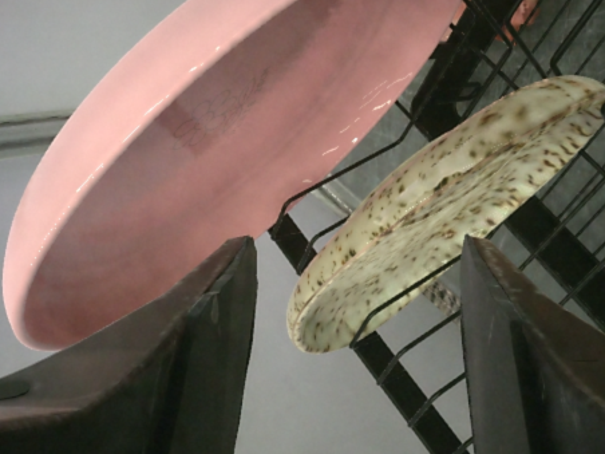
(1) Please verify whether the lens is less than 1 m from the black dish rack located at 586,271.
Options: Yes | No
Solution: Yes
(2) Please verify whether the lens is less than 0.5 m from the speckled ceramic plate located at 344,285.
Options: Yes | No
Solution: Yes
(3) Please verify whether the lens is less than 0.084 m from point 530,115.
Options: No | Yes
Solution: No
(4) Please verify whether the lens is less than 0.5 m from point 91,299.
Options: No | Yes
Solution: Yes
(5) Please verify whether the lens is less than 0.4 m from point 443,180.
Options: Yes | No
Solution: Yes
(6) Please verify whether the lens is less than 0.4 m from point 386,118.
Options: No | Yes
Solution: No
